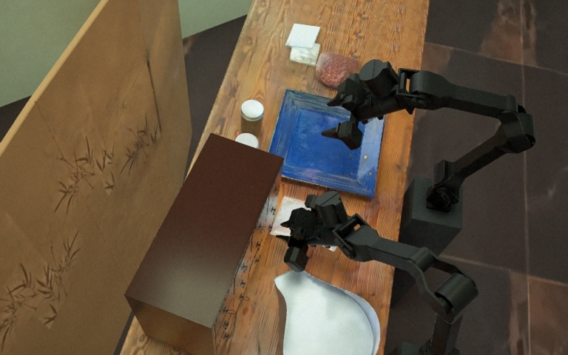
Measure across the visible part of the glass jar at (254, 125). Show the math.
Actual span ≈ 6.3 cm
Edge pixels: (240, 125), (262, 126)
Apparent span = √((262 - 240)² + (126 - 125)²) = 22 px
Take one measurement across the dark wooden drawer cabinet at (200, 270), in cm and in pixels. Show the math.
Actual span ≈ 47.4 cm
Edge pixels: (162, 342), (264, 151)
Apparent span = √((264 - 162)² + (342 - 151)²) = 217 px
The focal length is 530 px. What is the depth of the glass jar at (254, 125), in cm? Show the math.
Depth = focal length · actual span / apparent span = 530 · 6.3 / 22 = 151.8 cm
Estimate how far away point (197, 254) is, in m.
1.039
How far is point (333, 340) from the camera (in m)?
1.273
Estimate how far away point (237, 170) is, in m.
1.144
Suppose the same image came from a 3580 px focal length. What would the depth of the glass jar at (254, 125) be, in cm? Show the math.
Depth = focal length · actual span / apparent span = 3580 · 6.3 / 22 = 1025.2 cm
